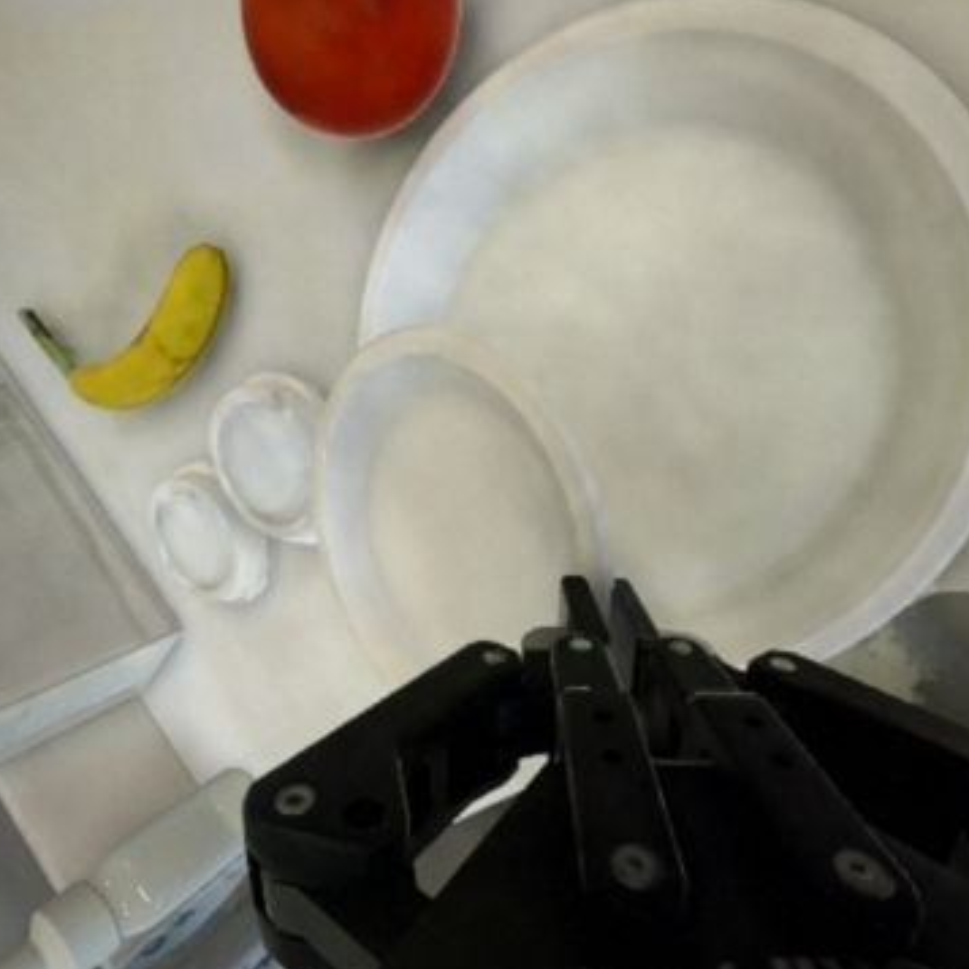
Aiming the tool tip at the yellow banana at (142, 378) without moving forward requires 8.7 inches to the left and 2.0 inches up.
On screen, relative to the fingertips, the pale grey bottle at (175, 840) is lower.
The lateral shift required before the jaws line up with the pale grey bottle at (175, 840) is 8.9 inches to the left.
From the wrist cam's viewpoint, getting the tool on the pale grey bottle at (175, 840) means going down.
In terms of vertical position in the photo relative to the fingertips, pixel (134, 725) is further down.
